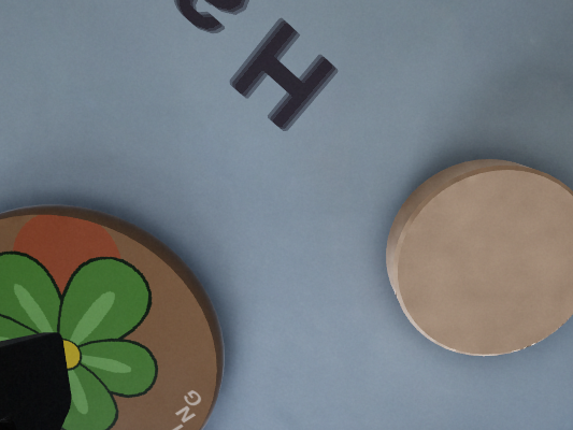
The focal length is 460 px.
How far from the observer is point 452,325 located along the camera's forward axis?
13.1 cm

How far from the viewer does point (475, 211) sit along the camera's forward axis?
123 millimetres

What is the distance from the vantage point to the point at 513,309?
13.0 cm

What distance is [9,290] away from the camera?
5.51 inches

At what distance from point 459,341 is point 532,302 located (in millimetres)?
23

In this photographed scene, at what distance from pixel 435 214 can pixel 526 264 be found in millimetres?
30

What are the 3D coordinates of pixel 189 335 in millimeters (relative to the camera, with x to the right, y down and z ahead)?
(-29, 37, 142)

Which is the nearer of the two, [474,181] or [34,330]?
[474,181]

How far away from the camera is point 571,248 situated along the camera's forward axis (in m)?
0.124

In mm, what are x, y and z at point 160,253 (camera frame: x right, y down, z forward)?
(-37, 11, 136)

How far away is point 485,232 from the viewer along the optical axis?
0.407ft

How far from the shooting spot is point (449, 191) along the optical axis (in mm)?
121

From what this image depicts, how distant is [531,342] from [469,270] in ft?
0.099

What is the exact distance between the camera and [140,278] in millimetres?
138

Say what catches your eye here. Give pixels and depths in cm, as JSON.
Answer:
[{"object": "round tan disc", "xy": [498, 261], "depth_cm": 12.6}]

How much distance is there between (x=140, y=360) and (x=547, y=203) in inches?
5.01
